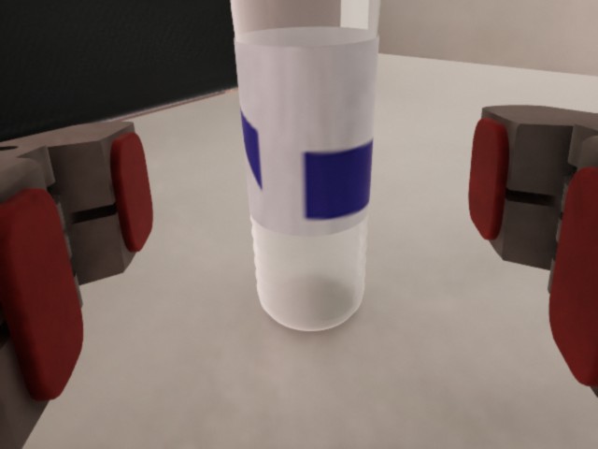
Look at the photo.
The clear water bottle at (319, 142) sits 18 centimeters from the camera.
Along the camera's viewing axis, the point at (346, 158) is 19 centimeters out.
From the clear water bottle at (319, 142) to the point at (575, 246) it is 12 centimeters.
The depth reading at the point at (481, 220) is 12 centimeters.
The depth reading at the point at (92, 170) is 11 centimeters.
